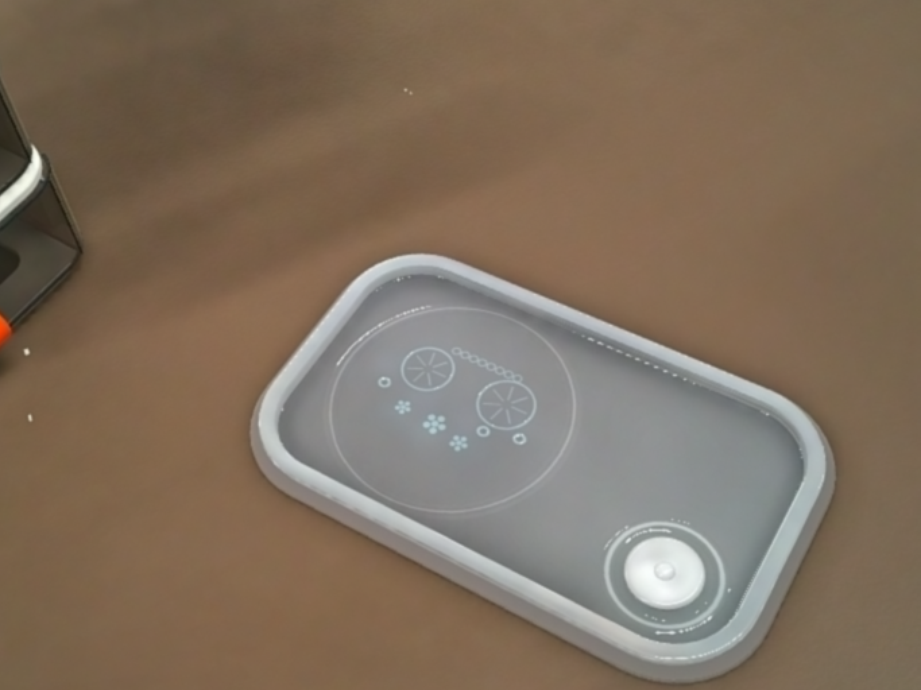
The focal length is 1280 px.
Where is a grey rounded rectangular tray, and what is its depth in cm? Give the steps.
Position in the image: (666, 549)
Opposite edges: (307, 336), (794, 579)
Apparent size = √((794 − 307)² + (579 − 336)²) = 544 px
Actual size ≈ 19.3 cm
Depth = focal length × actual size ÷ apparent size = 1280 × 19.3 ÷ 544 = 45.4 cm
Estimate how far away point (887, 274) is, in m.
0.49
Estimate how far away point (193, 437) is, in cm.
47.2
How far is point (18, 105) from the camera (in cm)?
59.1
